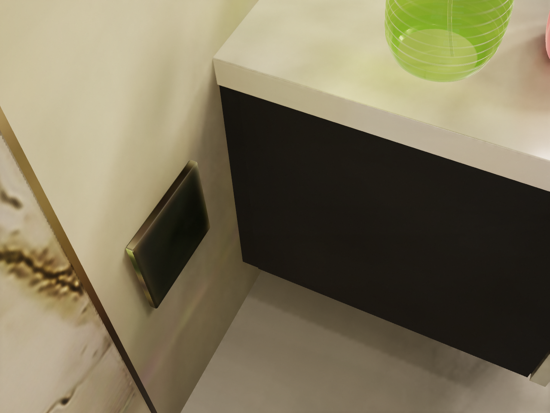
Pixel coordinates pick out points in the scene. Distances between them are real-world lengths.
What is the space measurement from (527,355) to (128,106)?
0.442m

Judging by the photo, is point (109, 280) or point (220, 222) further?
point (220, 222)

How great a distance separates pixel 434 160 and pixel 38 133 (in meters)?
0.275

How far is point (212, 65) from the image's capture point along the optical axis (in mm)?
495

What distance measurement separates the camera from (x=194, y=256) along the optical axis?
59.5cm

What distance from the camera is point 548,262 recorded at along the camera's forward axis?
495mm

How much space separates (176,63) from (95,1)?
10.5cm

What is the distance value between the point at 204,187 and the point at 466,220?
223 mm

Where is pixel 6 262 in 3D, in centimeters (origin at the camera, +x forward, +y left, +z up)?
(34.8, 14.6, -3.0)

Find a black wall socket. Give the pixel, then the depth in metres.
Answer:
(154, 265), 0.502 metres

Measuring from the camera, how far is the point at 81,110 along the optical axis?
0.363 metres

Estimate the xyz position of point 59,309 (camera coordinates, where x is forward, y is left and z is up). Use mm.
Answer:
(413, 139, -67)

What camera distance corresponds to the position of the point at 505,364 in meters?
0.645

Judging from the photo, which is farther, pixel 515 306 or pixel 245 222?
pixel 245 222

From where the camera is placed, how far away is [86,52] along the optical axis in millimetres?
349

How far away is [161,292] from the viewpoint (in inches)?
20.98

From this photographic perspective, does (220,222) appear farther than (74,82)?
Yes

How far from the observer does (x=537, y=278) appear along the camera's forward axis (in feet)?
1.692
